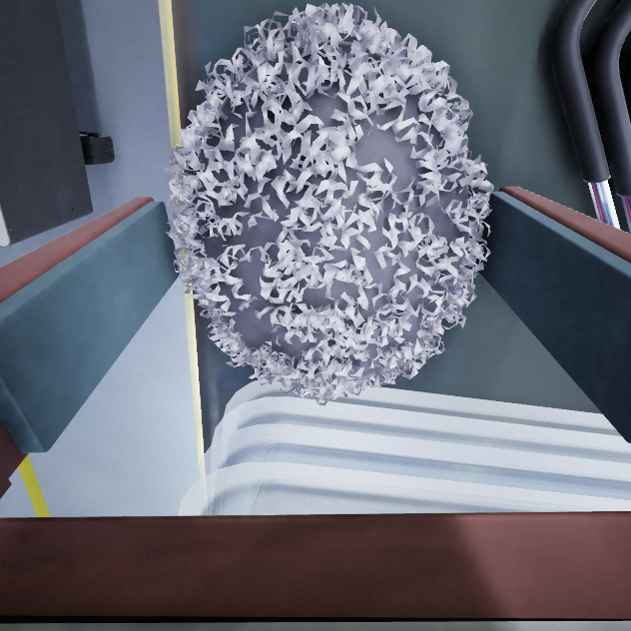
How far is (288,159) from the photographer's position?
7.3 centimetres

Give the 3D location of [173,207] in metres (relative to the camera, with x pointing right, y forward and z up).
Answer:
(-0.031, 0.082, 0.024)

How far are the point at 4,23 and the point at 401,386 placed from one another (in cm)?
61.5

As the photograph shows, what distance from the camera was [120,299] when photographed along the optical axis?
7.1 centimetres

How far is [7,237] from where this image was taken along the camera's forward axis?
47.3cm

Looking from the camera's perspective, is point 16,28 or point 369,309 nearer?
point 369,309

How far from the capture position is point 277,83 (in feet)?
0.233

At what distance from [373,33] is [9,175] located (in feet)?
1.858

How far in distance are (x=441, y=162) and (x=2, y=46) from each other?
0.603 m

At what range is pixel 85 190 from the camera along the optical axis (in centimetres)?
62.1

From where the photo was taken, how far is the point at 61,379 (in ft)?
0.180

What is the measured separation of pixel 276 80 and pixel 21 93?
58.9 centimetres

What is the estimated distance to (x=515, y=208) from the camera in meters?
0.078

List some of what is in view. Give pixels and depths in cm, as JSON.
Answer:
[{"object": "black wire harness", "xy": [564, 26], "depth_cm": 8.3}, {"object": "scourer", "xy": [325, 166], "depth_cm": 7.1}]

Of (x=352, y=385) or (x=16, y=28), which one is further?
(x=16, y=28)

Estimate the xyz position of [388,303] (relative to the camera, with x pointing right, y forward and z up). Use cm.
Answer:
(1.6, 8.4, 0.3)

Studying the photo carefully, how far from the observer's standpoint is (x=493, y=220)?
0.289 feet

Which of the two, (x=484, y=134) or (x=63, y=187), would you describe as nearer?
(x=484, y=134)
